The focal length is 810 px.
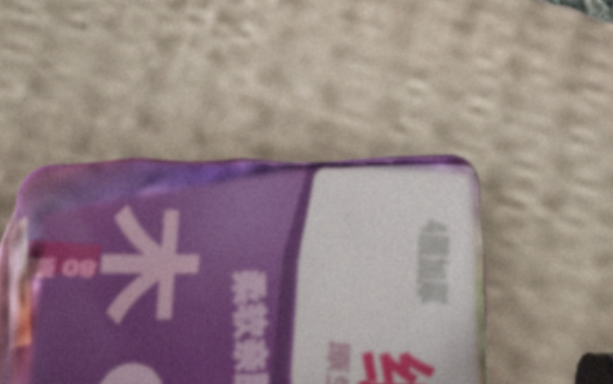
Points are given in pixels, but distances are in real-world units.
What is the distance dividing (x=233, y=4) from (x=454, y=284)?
78 millimetres

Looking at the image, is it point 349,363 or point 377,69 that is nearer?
point 349,363

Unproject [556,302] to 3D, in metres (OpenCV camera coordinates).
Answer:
(0.048, 0.021, 0.161)

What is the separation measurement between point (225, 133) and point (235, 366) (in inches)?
2.38

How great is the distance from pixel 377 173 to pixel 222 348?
0.03 meters

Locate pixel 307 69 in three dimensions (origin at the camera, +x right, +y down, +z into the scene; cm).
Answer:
(0.0, -2.4, 16.2)

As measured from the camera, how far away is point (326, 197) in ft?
0.38

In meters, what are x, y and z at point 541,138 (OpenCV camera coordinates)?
(0.046, -0.011, 0.164)

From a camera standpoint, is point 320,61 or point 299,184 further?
point 320,61

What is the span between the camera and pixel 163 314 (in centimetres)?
11.1

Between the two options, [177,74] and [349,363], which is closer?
[349,363]

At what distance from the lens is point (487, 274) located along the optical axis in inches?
6.33

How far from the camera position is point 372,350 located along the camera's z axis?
0.369 ft

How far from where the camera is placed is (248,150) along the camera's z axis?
0.524 ft

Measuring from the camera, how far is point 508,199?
0.533 ft

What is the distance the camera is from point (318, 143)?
161mm

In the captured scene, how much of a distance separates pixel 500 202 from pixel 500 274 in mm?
14

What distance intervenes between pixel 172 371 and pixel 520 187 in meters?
0.08

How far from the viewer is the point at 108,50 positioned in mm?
160

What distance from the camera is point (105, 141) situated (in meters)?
0.16

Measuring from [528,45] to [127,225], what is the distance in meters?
0.10
